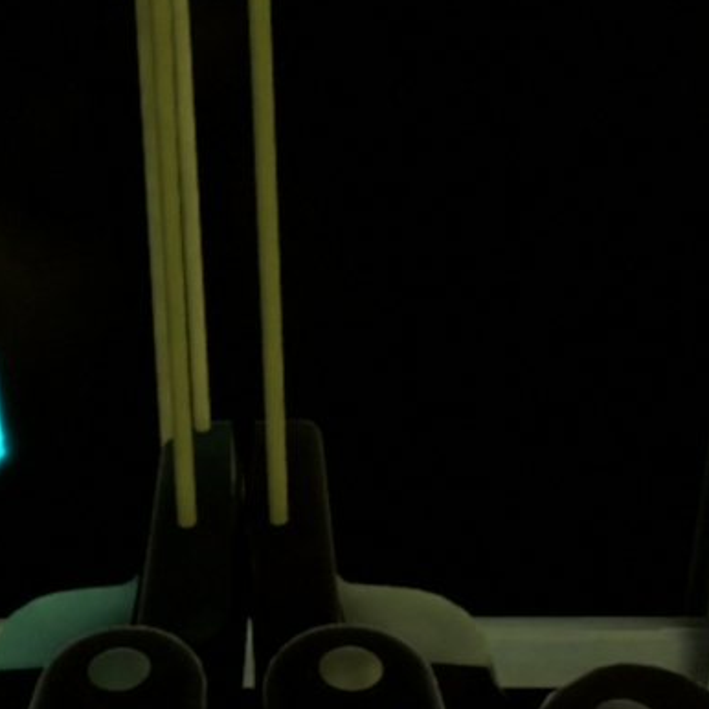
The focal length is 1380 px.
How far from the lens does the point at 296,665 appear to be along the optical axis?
0.098 metres

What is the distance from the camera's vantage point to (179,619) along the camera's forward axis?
10.6cm

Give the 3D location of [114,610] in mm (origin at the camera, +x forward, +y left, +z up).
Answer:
(111, 20, -21)

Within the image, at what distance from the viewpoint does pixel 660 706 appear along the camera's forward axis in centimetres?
9.6

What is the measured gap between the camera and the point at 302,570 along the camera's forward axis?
0.113 metres

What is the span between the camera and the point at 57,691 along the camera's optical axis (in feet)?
0.308

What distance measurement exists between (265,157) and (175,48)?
18mm

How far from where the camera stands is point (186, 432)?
114mm

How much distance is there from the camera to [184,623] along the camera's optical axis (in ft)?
0.347

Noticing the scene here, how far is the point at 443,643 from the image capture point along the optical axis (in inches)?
4.32

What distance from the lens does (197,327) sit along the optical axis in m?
0.129

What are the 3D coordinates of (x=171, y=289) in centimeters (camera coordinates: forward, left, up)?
(10.9, 1.5, 0.5)

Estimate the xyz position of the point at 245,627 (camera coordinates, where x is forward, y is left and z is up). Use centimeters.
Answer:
(12.2, 1.0, -2.4)
